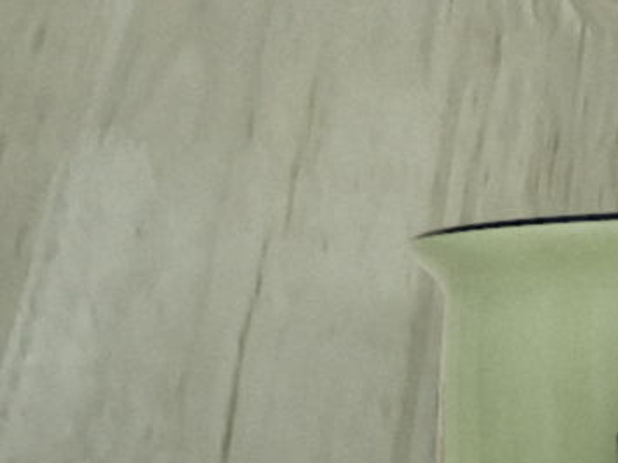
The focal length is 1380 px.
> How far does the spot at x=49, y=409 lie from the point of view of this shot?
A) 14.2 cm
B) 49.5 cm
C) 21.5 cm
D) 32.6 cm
D
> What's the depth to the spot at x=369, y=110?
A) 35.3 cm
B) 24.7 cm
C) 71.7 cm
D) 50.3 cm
A
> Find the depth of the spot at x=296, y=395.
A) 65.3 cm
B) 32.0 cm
B
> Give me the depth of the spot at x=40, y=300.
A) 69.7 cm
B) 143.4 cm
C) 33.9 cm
C
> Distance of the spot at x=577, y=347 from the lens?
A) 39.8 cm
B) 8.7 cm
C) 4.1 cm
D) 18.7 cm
D
